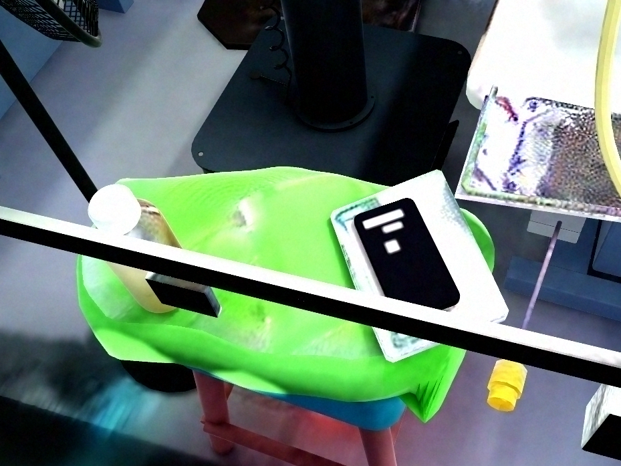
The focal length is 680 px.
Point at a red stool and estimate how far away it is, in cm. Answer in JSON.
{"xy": [378, 458], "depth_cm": 109.8}
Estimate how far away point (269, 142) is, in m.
1.507
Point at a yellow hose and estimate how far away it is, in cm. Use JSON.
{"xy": [602, 67], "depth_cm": 51.6}
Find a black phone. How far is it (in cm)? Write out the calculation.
Position in the image: (416, 282)
Opposite edges: (375, 273), (436, 246)
Size in pixels = √((436 - 375)² + (273 - 246)²) = 67 px
Actual size ≈ 7.9 cm
Distance = focal length · actual size / size in pixels = 680 · 7.9 / 67 = 80.2 cm
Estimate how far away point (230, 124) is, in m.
1.546
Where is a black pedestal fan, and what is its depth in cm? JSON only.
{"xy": [49, 133], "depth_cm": 97.3}
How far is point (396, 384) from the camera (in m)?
0.811
